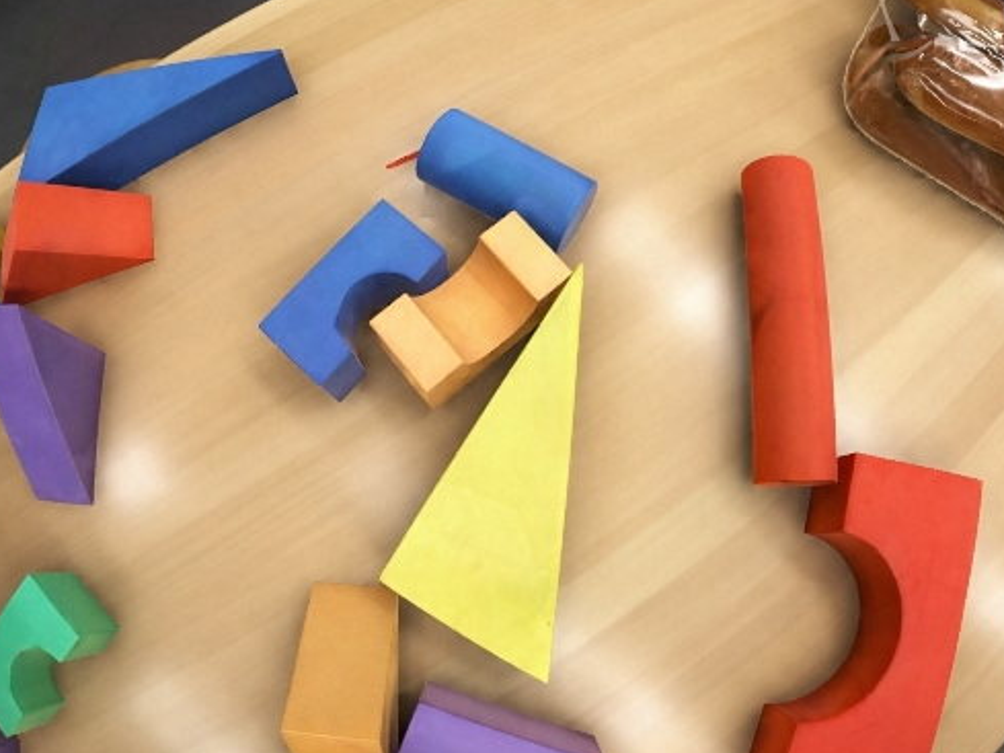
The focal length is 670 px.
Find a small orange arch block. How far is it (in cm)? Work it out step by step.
Location: (506, 282)
Edges: (398, 368), (547, 245)
Size in pixels = √((547 − 398)² + (368 − 245)²) = 193 px
Real size ≈ 7.8 cm
Depth = focal length × real size / size in pixels = 670 × 7.8 / 193 = 27.1 cm
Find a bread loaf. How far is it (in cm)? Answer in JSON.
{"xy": [992, 115], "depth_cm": 27.4}
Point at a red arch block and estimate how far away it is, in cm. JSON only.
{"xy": [898, 712], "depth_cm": 21.7}
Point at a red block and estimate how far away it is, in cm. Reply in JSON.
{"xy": [60, 245], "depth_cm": 25.7}
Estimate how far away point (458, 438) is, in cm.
28.1
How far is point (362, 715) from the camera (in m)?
0.203
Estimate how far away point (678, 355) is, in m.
0.298
